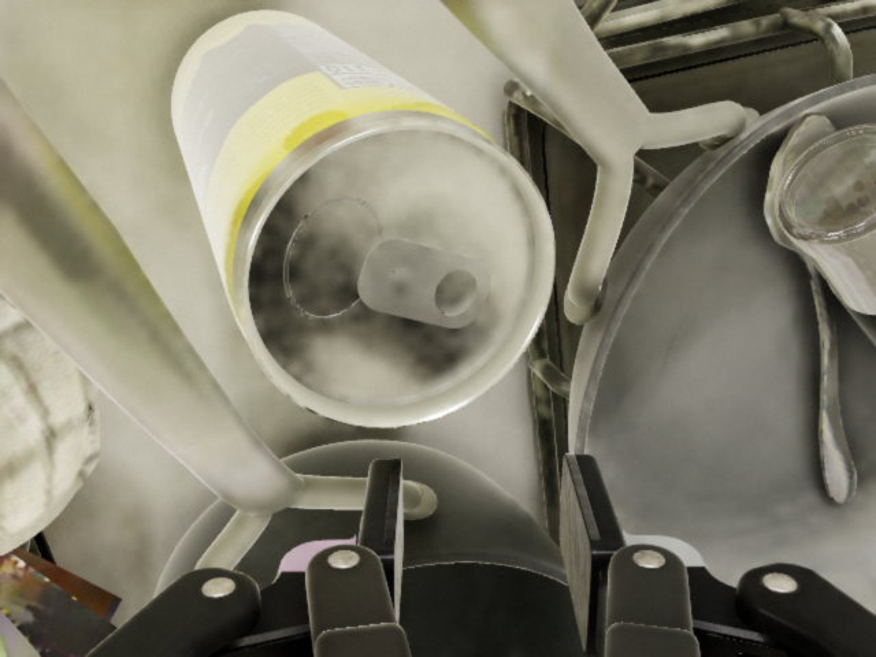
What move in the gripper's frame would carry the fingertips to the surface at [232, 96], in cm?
5.1 centimeters left / 7.7 centimeters up / 2.6 centimeters forward
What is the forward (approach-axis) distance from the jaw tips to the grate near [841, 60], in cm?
14.0 centimeters
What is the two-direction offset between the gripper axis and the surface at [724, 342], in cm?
9.0 centimeters right / 1.5 centimeters down
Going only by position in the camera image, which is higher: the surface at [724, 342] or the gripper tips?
The surface at [724, 342]
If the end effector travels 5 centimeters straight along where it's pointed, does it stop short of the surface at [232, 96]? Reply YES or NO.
NO
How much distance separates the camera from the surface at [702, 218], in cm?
30.2 centimeters
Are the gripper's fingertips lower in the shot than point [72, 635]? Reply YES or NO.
NO
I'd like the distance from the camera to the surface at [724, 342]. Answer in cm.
32.6 centimeters
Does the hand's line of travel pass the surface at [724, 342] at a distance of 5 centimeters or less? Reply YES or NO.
NO
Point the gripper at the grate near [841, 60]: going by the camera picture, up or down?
Up
